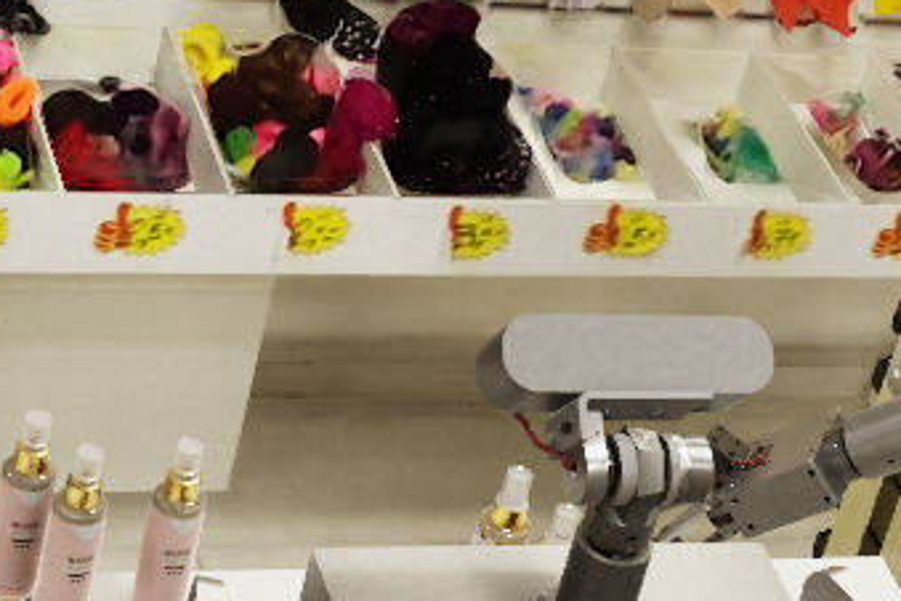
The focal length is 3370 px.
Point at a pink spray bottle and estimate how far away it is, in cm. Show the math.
Location: (57, 583)
Endpoints: (45, 535), (100, 546)
Size in the image = sqrt((100 - 45)**2 + (546 - 535)**2) = 56 px
True size ~ 4.2 cm
Depth = focal length * true size / size in the image = 3370 * 4.2 / 56 = 252.8 cm
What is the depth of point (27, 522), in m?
2.53
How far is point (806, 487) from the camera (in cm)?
241.9
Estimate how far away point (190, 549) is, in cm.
255.0
